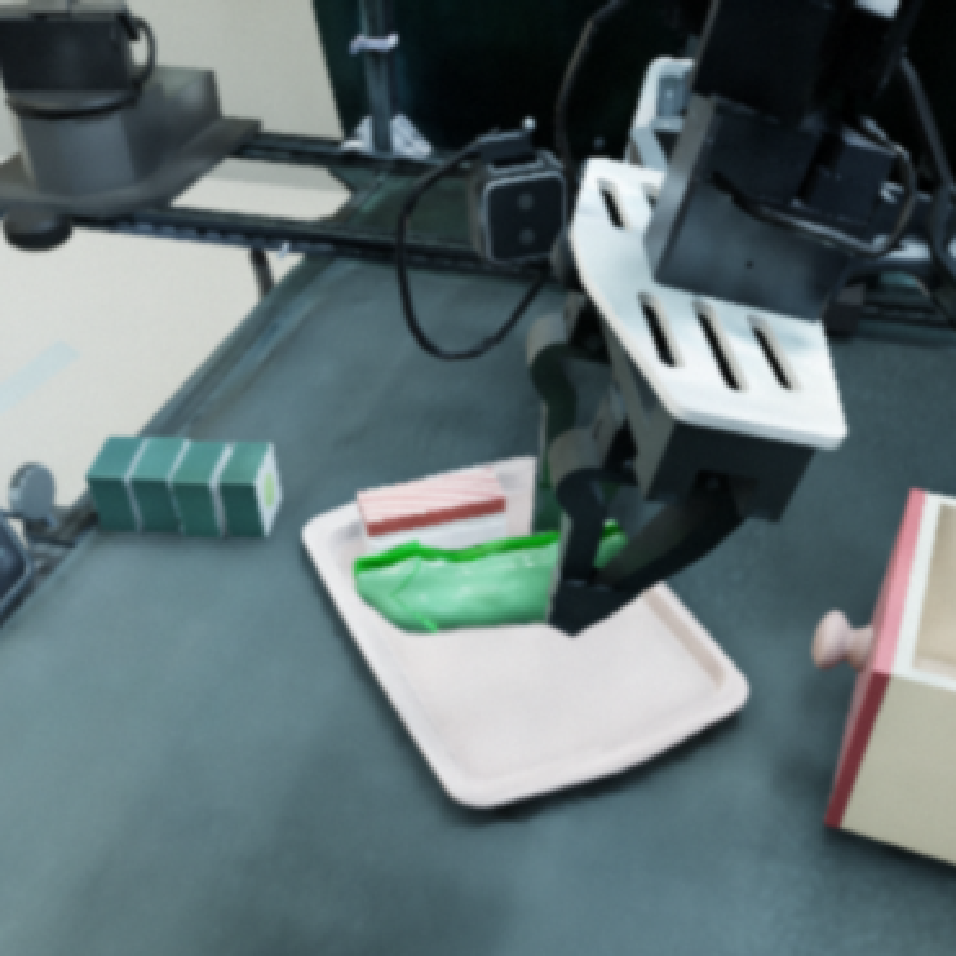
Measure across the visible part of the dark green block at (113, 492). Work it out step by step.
Actual size ≈ 5.0 cm
Edge pixels: (111, 529), (117, 437)
Size in pixels = √((117 - 111)² + (529 - 437)²) = 92 px
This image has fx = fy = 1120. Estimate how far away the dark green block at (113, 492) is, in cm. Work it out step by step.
Distance from the camera = focal length · actual size / size in pixels = 1120 · 5.0 / 92 = 60.9 cm
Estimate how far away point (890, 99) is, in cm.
87.5
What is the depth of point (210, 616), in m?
0.553
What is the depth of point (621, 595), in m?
0.337
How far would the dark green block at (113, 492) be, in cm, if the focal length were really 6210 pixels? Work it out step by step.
Distance from the camera = focal length · actual size / size in pixels = 6210 · 5.0 / 92 = 337.5 cm
